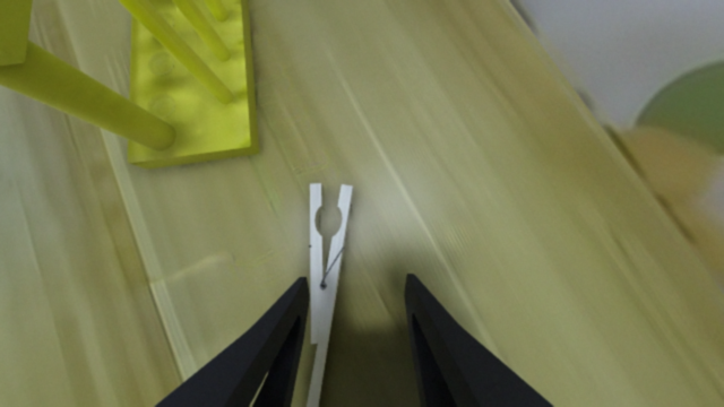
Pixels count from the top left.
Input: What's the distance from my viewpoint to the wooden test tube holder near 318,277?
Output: 12.6 cm
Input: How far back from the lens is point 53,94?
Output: 8.6 cm
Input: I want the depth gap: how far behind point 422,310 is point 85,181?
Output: 7.5 cm
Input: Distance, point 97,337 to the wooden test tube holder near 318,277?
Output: 13.8 cm
